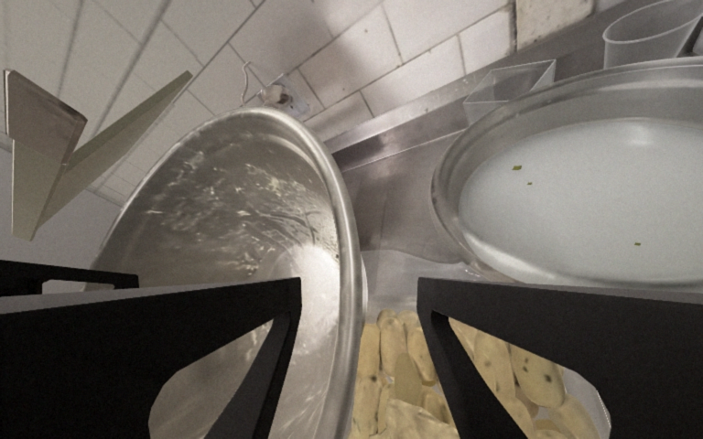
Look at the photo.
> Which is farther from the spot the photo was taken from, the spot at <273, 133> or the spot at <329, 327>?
Ranking the spot at <273, 133> and the spot at <329, 327> by depth, the farther comes out as the spot at <329, 327>.
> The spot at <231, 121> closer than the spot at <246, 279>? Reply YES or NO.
YES
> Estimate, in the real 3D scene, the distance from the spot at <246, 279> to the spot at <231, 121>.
From the spot at <246, 279> to the spot at <231, 121> it is 18.7 cm.
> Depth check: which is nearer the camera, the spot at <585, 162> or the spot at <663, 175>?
Between the spot at <663, 175> and the spot at <585, 162>, the nearer to the camera turns out to be the spot at <663, 175>.
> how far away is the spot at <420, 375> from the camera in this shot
Seen from the camera, the spot at <420, 375> lies at a depth of 22.0 cm.
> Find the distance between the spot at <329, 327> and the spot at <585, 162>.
The Euclidean distance from the spot at <329, 327> to the spot at <585, 162> measures 31.7 cm.
